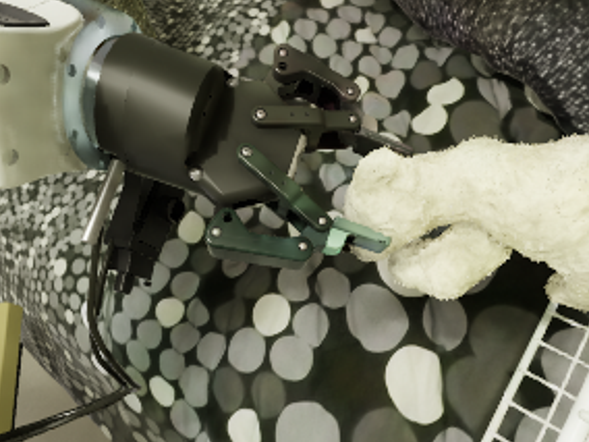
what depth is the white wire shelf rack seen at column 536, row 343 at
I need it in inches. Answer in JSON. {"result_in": 10.2}
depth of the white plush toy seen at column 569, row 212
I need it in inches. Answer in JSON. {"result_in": 6.5}
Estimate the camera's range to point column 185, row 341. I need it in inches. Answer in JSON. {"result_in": 19.5}
